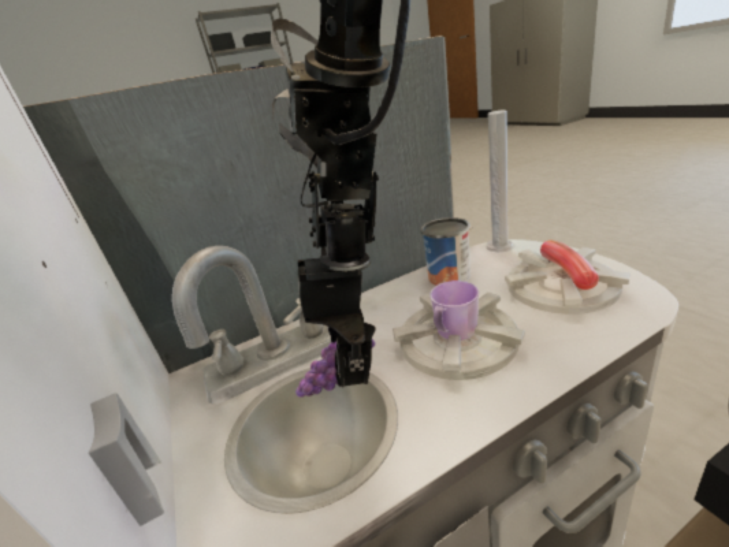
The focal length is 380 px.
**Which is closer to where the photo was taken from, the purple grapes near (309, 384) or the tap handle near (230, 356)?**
purple grapes

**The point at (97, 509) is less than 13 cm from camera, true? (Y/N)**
N.

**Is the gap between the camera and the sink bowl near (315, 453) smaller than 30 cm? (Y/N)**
N.

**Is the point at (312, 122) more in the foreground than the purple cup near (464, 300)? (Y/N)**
Y.

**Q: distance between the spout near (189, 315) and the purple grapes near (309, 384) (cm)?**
12.2

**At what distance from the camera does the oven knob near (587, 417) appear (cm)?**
35.8

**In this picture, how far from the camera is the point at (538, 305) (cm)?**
44.8

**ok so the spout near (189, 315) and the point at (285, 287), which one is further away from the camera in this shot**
point at (285, 287)

